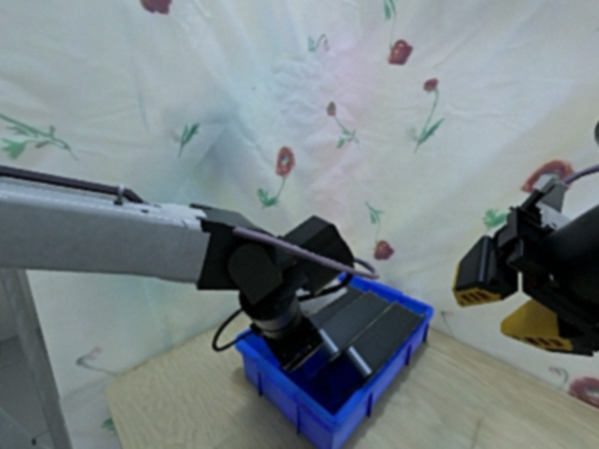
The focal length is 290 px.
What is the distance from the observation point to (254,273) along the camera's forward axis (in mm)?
253

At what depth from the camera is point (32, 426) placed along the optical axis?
130.4cm

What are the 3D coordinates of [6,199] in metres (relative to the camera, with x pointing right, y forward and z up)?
(-0.172, 0.179, 0.015)

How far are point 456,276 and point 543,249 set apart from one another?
74 mm

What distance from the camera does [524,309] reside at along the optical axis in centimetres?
26.6

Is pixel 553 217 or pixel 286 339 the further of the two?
pixel 286 339

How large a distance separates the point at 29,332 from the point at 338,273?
0.539 m

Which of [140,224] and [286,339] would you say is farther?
[286,339]

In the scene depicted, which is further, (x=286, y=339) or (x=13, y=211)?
(x=286, y=339)

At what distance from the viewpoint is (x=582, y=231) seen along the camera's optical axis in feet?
0.608

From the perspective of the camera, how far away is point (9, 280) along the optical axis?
47.4cm

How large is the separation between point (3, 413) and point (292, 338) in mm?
259

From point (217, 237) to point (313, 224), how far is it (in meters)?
0.115

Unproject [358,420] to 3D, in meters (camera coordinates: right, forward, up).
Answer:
(0.099, 0.479, -0.318)

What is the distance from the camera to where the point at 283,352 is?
0.373 meters

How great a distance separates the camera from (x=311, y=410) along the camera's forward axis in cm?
41.4

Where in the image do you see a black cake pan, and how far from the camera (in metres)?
(355, 365), 0.465 metres

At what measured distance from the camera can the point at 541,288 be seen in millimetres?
199
